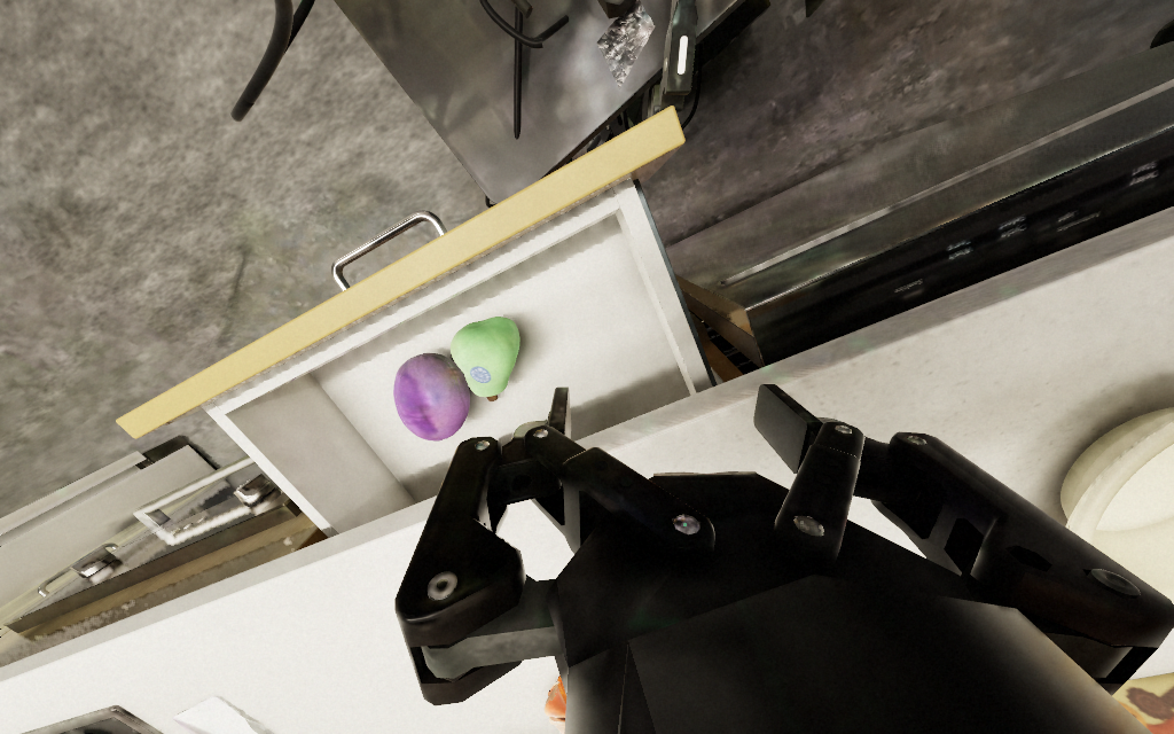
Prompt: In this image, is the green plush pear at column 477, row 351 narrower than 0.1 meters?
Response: yes

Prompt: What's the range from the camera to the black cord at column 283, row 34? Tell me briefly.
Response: I'd say 0.12 meters.

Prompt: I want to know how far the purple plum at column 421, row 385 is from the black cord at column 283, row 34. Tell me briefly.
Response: Approximately 0.25 meters.

